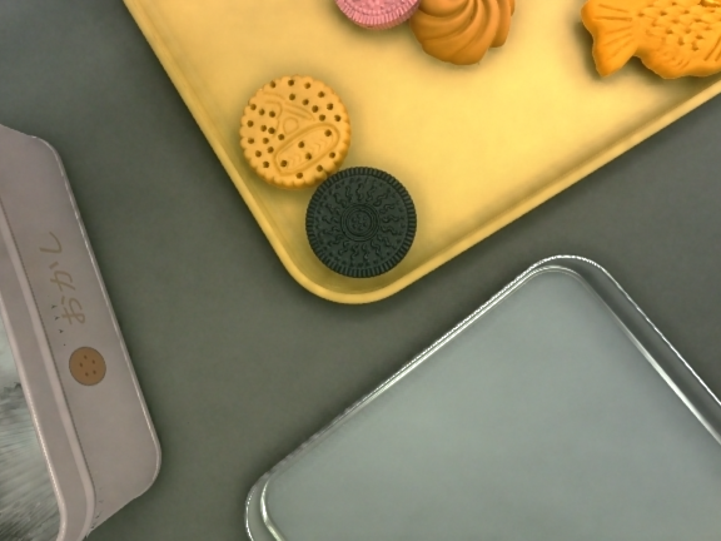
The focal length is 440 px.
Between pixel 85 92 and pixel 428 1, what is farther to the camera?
pixel 85 92

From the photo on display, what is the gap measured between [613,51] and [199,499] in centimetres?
26.1

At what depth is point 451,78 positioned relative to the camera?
19.3cm

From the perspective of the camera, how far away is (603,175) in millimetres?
192

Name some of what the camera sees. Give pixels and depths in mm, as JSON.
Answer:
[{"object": "orange round cookie", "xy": [283, 139], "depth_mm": 187}, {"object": "black round cookie", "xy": [377, 214], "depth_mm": 182}]

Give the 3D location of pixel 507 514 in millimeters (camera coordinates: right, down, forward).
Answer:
(63, 105, 193)

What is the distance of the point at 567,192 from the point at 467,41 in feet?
0.248

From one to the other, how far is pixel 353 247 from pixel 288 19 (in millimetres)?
109

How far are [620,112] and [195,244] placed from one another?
0.194 metres

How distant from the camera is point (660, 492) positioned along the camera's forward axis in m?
0.188

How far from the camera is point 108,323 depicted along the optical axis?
0.650 ft

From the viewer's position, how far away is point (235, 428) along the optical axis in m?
0.202

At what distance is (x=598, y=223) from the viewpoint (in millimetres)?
192

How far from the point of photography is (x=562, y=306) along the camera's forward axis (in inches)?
7.55

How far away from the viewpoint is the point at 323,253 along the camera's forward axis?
18.4cm

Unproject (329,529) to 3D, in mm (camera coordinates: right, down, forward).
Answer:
(-14, 116, 198)

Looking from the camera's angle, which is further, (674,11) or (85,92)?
(85,92)
